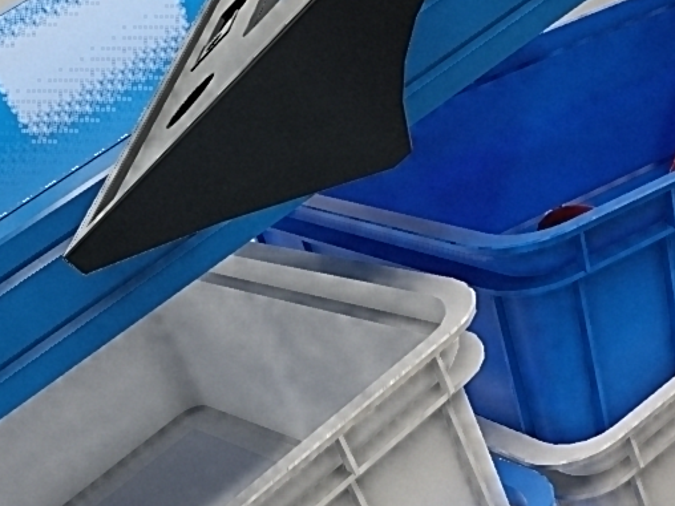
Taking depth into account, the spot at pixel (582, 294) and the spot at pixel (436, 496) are 13.1 cm apart.
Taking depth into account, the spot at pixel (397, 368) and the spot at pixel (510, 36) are 15.5 cm apart.
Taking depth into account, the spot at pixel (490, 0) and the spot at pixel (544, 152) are 48.8 cm apart.
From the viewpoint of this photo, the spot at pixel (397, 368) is 61.7 cm away.
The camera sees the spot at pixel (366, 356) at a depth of 72.9 cm.
